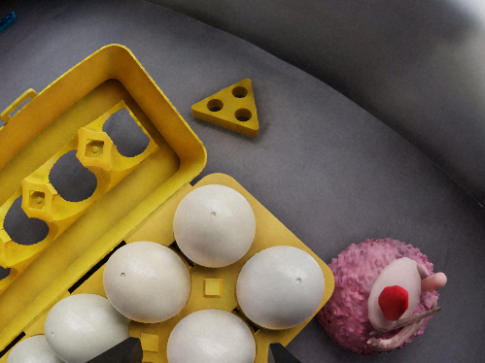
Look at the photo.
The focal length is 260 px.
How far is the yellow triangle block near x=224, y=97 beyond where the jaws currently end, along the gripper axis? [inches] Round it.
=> around 4 inches
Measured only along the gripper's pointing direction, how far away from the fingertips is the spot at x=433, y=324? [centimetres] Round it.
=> around 4 centimetres
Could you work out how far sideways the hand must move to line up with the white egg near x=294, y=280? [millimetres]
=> 34 millimetres to the right
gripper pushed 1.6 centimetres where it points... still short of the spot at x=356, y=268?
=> yes
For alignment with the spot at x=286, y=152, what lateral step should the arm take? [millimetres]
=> 50 millimetres to the right
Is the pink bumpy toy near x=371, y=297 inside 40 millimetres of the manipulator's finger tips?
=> no
